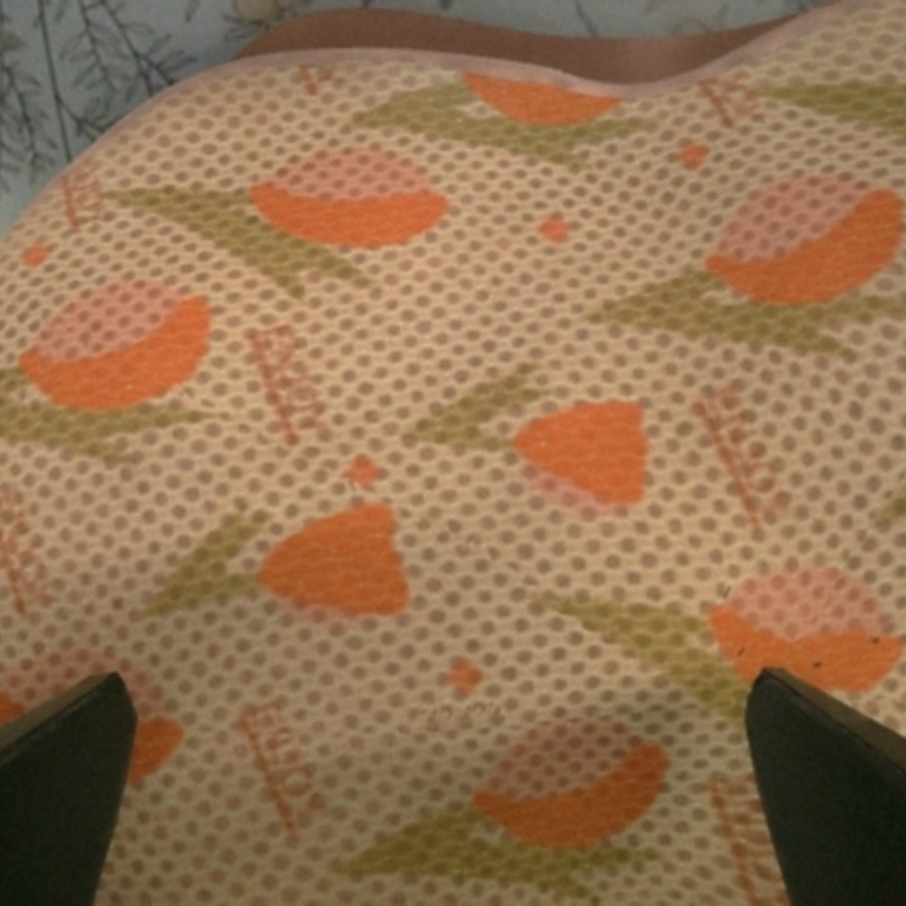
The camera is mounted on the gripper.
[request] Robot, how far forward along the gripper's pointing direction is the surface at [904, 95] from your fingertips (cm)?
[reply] 9.4
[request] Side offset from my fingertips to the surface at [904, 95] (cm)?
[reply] 8.2 right
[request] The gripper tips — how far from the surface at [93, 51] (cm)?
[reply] 16.7
